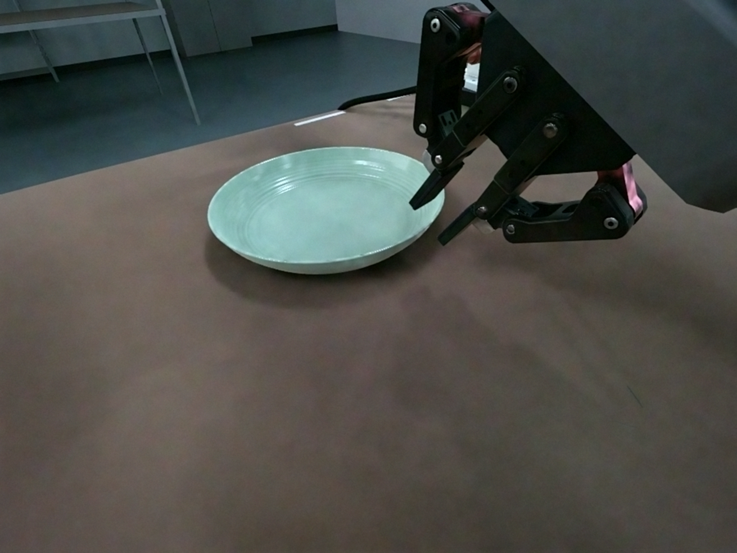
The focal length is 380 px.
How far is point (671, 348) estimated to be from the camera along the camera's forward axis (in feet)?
0.715

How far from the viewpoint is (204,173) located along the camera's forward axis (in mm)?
435

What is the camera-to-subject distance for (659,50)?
0.216ft

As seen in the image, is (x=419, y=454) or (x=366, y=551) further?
(x=419, y=454)

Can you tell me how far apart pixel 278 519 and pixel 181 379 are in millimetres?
100

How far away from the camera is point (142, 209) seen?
37.8cm

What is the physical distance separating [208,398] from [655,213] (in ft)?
1.230

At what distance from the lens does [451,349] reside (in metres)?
0.225

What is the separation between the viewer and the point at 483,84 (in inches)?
6.81

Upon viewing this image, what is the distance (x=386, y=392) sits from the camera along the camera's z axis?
0.206 metres

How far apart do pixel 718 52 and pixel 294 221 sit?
0.305 metres

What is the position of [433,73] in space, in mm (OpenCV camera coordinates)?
(32, -100, 185)

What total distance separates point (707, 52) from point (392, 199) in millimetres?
305

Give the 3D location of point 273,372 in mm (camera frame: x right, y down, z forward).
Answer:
(-55, 56, 219)

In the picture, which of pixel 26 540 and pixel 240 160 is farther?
pixel 240 160

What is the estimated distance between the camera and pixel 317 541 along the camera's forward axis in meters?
0.154

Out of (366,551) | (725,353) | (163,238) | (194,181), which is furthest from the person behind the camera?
(194,181)

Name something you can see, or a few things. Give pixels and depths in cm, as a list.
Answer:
- green plate (278, 225): 33.6 cm
